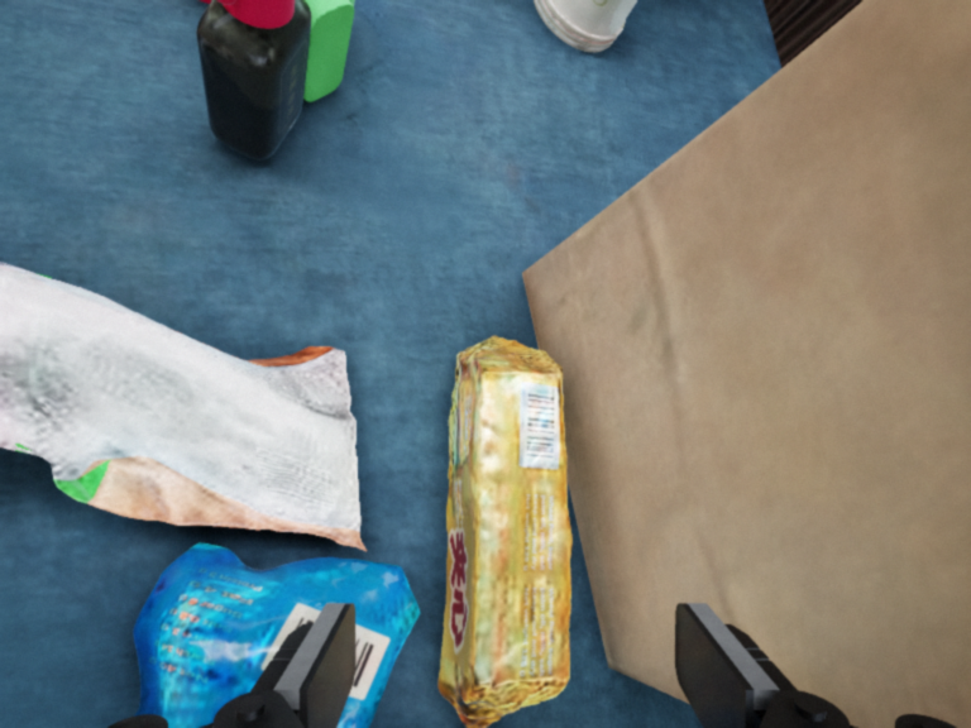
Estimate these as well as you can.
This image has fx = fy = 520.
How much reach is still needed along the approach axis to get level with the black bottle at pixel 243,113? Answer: About 10.0 centimetres along the axis.
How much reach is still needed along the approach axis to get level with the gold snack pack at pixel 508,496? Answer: About 8.5 centimetres along the axis.
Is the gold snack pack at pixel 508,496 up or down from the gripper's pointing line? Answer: Move up.
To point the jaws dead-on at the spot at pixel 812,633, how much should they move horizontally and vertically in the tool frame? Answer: The sideways and vertical offset from the gripper's axis to the spot at pixel 812,633 is 9.3 centimetres to the right and 1.2 centimetres down.
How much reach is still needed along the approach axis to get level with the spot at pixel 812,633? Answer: About 1.6 centimetres along the axis.
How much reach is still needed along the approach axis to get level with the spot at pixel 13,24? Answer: About 10.9 centimetres along the axis.
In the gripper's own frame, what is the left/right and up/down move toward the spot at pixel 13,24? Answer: Aligning the claw with the spot at pixel 13,24 in the end effector's frame takes 22.9 centimetres to the left and 22.7 centimetres up.
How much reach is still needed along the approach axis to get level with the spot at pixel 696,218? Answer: About 6.2 centimetres along the axis.
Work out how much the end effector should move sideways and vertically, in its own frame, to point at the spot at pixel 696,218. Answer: The in-plane displacement from the gripper axis to the spot at pixel 696,218 amounts to 7.3 centimetres to the right and 12.6 centimetres up.
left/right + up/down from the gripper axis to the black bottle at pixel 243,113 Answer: Move 11.8 centimetres to the left and 18.3 centimetres up.
